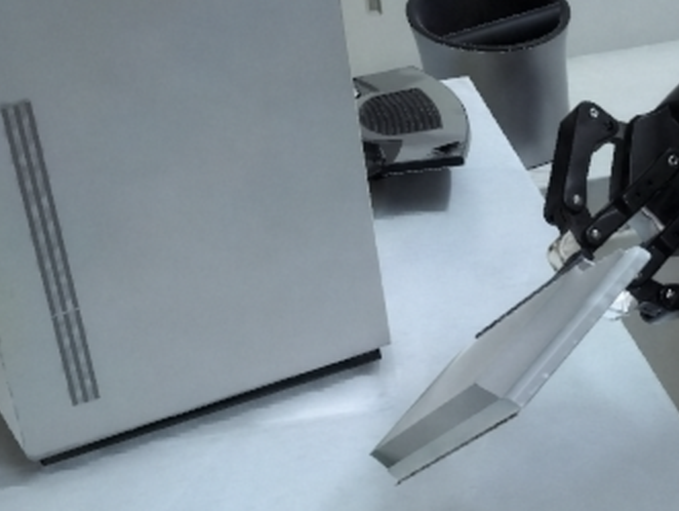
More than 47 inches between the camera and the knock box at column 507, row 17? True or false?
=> True
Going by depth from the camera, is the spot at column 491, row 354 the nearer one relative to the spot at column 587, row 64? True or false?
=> True
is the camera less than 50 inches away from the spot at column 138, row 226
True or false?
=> True
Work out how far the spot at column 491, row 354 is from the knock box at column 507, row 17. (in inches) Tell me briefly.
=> Somewhere around 44.3 inches.
